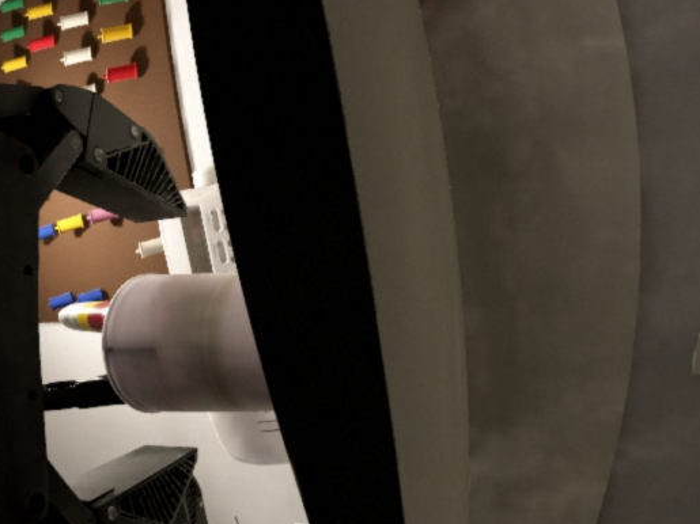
- how much further is the surface at (555, 417) than the surface at (634, 197) from the cam
Round it.
- Depth difference is 0.11 metres.
- How far away does the surface at (483, 140) sit from the point where this was shot? Round it.
- Around 0.49 metres.
- Estimate the distance from the camera to the surface at (325, 386). Round it.
- Roughly 0.10 metres.
- Along the viewing direction, how far away is the surface at (203, 321)? Round it.
- About 0.16 metres from the camera.
- How far off is the surface at (53, 60) from whoever took this picture? Round it.
- The depth is 0.70 metres.
